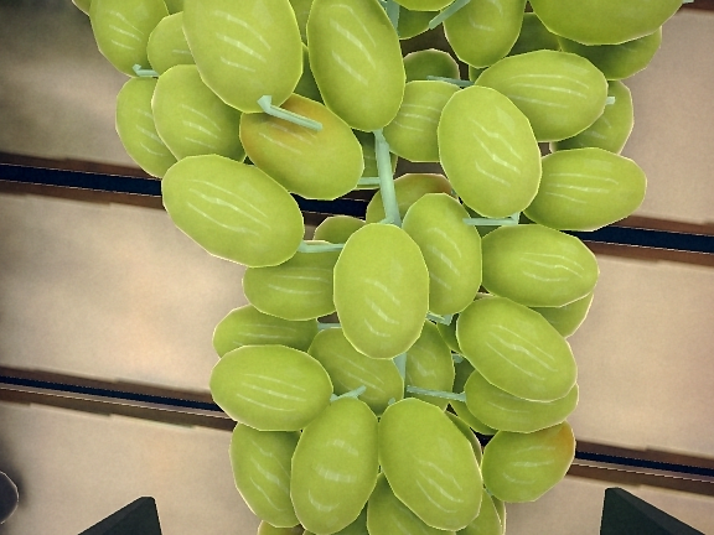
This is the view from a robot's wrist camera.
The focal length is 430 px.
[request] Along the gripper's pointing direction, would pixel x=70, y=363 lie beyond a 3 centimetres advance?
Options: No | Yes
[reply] Yes
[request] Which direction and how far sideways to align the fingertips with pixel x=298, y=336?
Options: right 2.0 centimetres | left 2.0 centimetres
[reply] left 2.0 centimetres
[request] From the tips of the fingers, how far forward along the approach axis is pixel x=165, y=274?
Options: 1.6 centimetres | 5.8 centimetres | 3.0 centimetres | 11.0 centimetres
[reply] 5.8 centimetres
